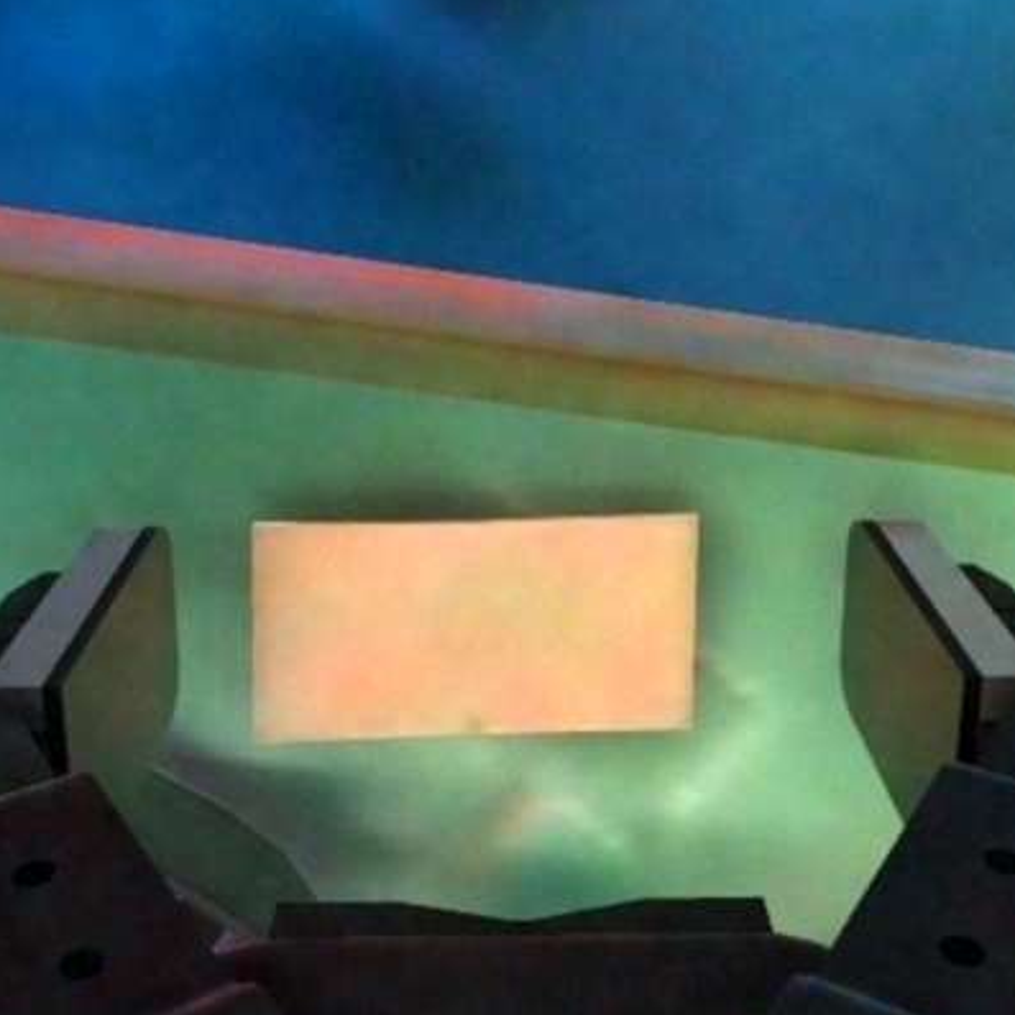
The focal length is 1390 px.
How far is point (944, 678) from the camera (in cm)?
11.9
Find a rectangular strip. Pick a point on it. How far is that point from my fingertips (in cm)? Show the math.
Where the fingertips would meet: at (510, 596), depth ≈ 15.4 cm
Rectangular strip: at (407, 619), depth ≈ 16.0 cm
Forward = object depth - fingertip depth = 16.0 - 15.4 = 0.6 cm
Right of the fingertips ≈ -1.2 cm
Down from the fingertips ≈ 0.4 cm
Distance = √(forward² + right² + down²) = √(0.6² + (-1.2)² + 0.4²) = 1.4 cm
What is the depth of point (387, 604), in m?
0.160
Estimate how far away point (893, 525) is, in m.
0.145
